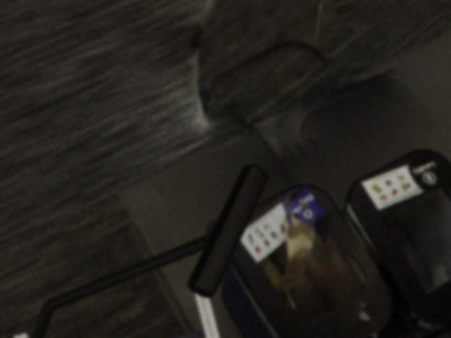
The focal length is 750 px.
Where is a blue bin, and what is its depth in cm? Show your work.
Location: (343, 318)
Endpoints: (253, 306), (360, 242)
Apparent size = sqrt((360 - 253)^2 + (306 - 242)^2) = 125 px
Real size: about 28.6 cm
Depth = focal length * real size / apparent size = 750 * 28.6 / 125 = 171.6 cm
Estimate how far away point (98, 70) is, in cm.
235.2
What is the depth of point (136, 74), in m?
2.36
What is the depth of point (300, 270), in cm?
161.1
